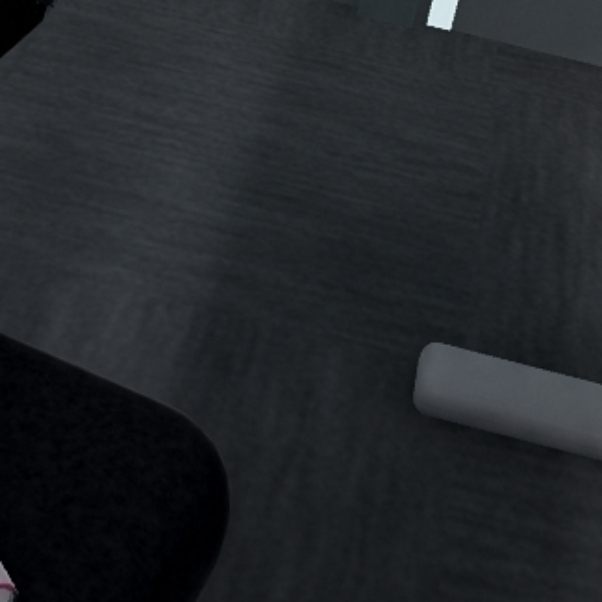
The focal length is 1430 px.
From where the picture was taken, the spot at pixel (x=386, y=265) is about 1.342 metres away.
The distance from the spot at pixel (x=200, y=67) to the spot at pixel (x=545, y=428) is 0.592 metres.
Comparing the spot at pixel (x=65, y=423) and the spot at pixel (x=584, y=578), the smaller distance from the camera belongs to the spot at pixel (x=65, y=423).
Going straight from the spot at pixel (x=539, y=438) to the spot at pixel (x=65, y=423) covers 0.778 metres.
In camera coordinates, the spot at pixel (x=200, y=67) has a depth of 1.539 metres.
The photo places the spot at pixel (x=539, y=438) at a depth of 1.186 metres.
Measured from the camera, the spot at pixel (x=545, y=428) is 1.180 metres away.
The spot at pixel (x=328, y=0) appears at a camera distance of 1.703 metres.
